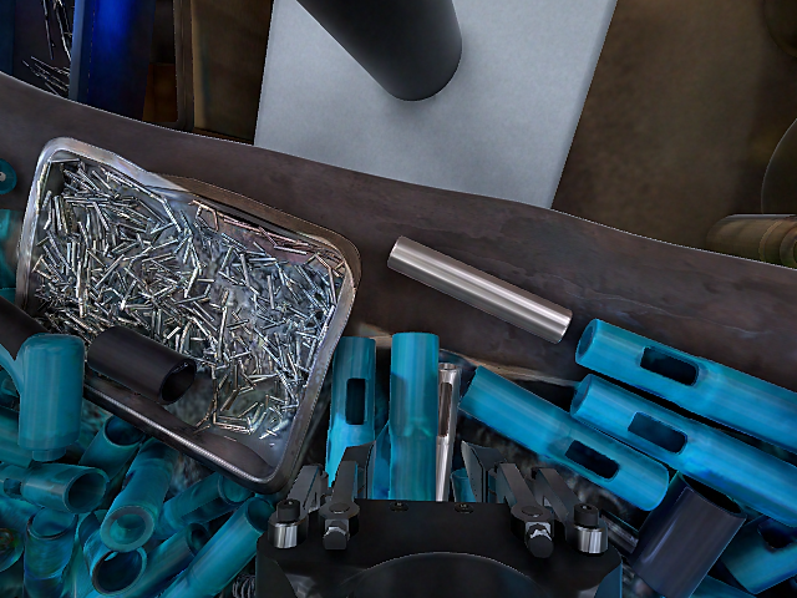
Q1. In the eye-in-hand camera, how far vertically is the teal pistol grip handle near x=51, y=408 from the gripper's approach line?
A1. Up 0.6 centimetres

Q2. Gripper fingertips — closer to the point at x=92, y=279 or the metal tray near x=245, y=465?
(A) the point at x=92, y=279 (B) the metal tray near x=245, y=465
A2. B

Q3. Please tell me the depth of the teal pistol grip handle near x=51, y=408 as seen from the camera.
(A) 51.4 centimetres (B) 15.4 centimetres (C) 28.1 centimetres
A3. C

Q4. Which one is the hand closer to, the point at x=538, y=386 or the blue sleeve near x=635, y=467?
(A) the blue sleeve near x=635, y=467 (B) the point at x=538, y=386
A4. B

Q5. Quick one: gripper-relative move to the point at x=45, y=122, all three components?
(A) left 29.6 centimetres / up 22.3 centimetres / forward 10.4 centimetres (B) right 29.6 centimetres / down 22.3 centimetres / forward 10.4 centimetres (C) right 29.6 centimetres / up 22.3 centimetres / forward 10.4 centimetres (D) left 29.6 centimetres / down 22.3 centimetres / forward 10.4 centimetres
A5. A

Q6. In which lateral direction, left or right, does the teal pistol grip handle near x=51, y=408 sit relative to the gripper?
(A) right (B) left
A6. B

